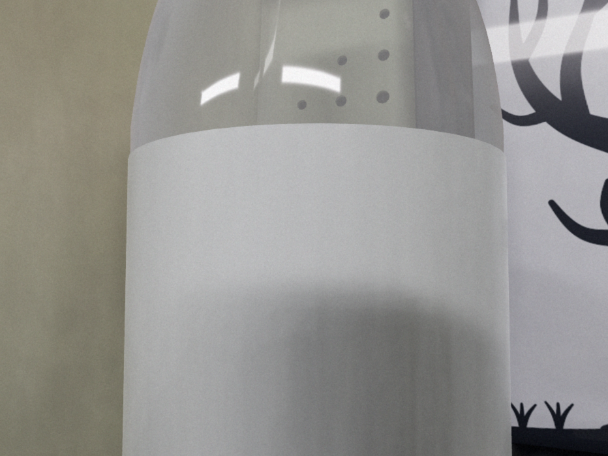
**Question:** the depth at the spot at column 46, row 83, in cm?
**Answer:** 7.8 centimetres

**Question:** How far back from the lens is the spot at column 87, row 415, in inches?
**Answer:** 3.4 inches

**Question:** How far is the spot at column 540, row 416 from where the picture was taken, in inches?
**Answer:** 4.3 inches

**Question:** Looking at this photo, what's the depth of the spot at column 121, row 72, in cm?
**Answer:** 9.4 centimetres

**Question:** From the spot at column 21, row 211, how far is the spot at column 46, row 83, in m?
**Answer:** 0.024 metres

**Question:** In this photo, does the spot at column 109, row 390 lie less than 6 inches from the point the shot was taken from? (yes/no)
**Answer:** Yes

